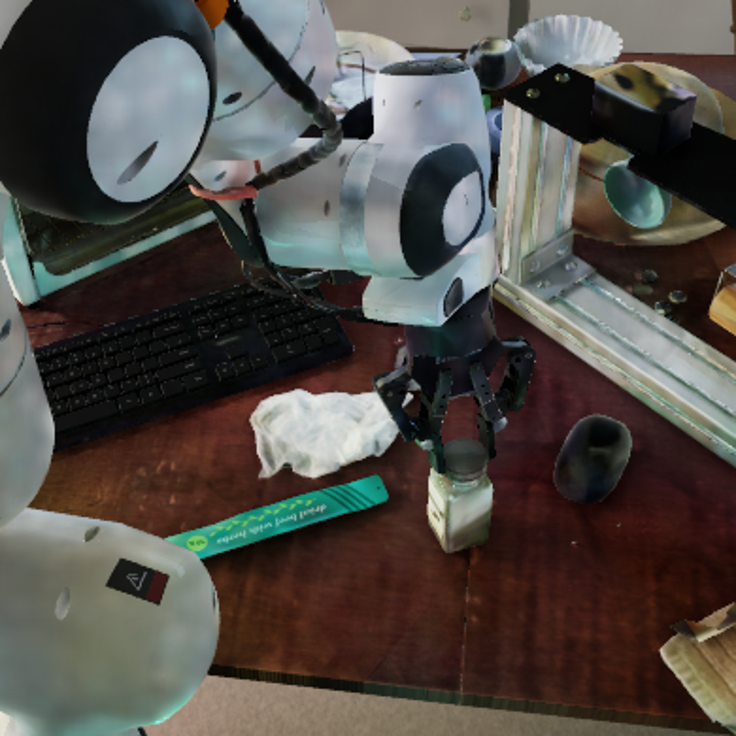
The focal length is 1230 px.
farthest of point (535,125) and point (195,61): point (535,125)
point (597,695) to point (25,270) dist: 73.1 cm
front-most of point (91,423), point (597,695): point (597,695)
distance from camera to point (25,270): 132.1 cm
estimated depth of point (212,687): 190.5 cm
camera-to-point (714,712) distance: 102.9 cm
